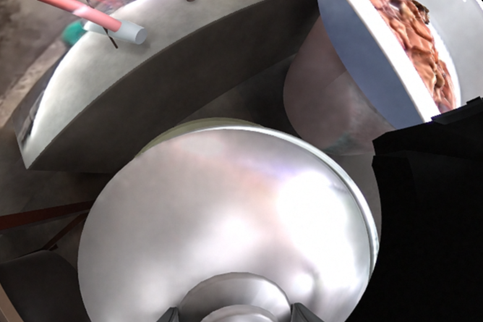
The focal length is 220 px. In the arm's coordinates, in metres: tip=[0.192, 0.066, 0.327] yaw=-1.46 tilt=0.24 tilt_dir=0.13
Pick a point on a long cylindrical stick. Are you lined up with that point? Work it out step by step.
Long cylindrical stick: at (97, 18)
Where the gripper would land: (226, 223)
Gap right in the image ≈ -0.215 m
Gap up in the image ≈ 0.333 m
Image right, in the arm's axes = (cos(yaw), sin(yaw)) = (cos(-1.46), sin(-1.46)) = (0.111, -0.994)
Image up, in the arm's axes = (-sin(yaw), cos(yaw)) = (0.994, 0.111)
Move = gap right · image right + gap up · image up = -0.215 · (0.111, -0.994) + 0.333 · (0.994, 0.111) = (0.307, 0.251) m
Target = tip + move = (0.192, 0.066) + (0.307, 0.251) = (0.499, 0.317) m
Length of the move = √(0.307² + 0.251²) = 0.397 m
Lined up (within 0.02 m)? 0.397 ≥ 0.02, so no
